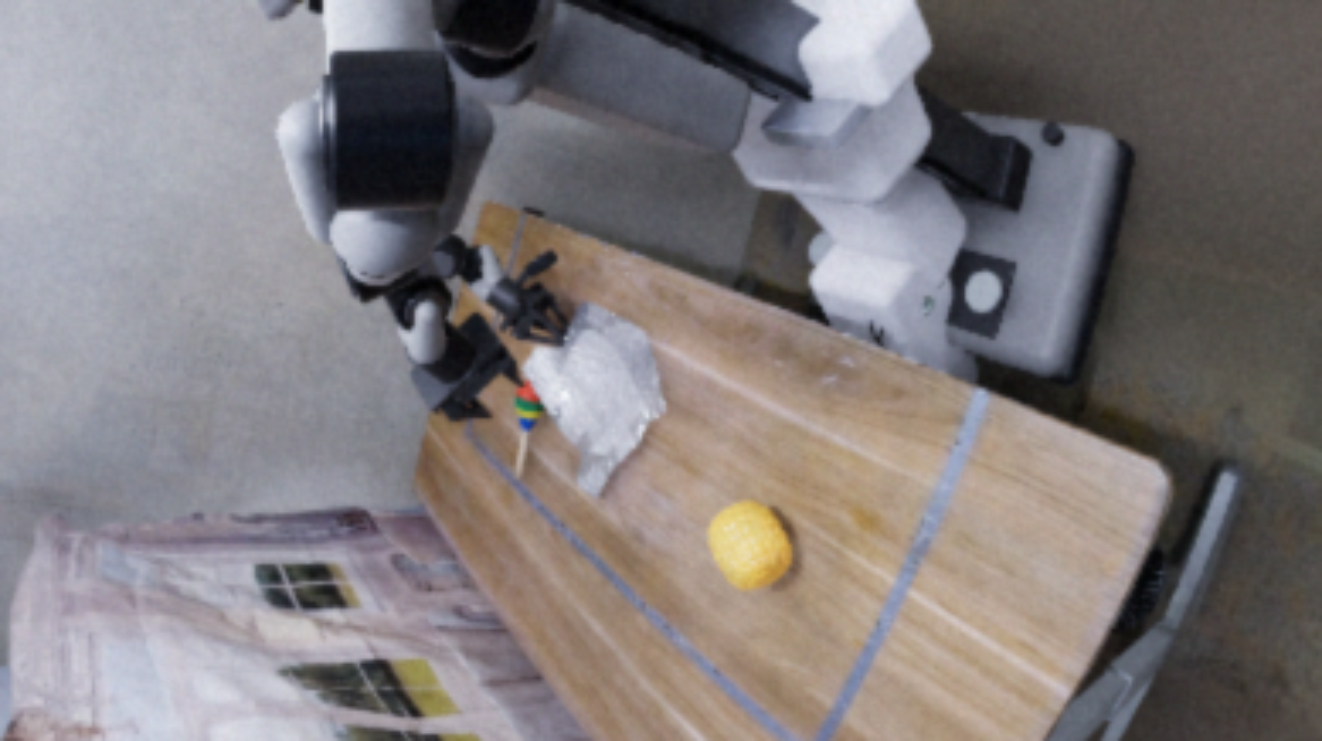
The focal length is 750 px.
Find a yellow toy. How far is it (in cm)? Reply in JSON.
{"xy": [745, 565], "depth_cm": 78.0}
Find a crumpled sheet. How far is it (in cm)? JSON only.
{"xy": [579, 375], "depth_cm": 124.0}
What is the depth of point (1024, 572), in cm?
57.9
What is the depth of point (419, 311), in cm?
67.3
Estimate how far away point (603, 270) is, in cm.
126.1
